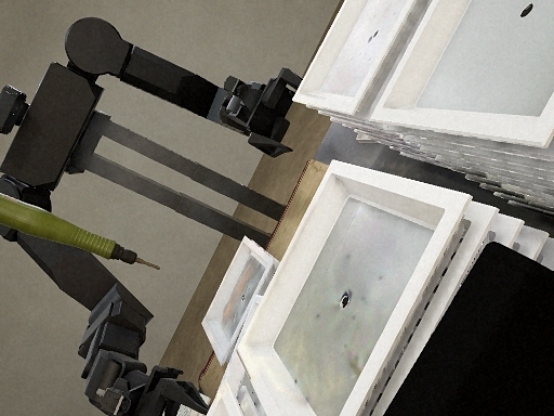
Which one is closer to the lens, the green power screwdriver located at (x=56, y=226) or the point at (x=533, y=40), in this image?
The point at (x=533, y=40).
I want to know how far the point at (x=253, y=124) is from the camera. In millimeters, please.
About 930 millimeters.
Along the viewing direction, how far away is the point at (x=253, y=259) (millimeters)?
About 1025 millimeters.
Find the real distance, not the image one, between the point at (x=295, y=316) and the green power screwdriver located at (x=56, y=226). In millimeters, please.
About 536 millimeters.
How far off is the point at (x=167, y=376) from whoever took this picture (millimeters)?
About 757 millimeters.
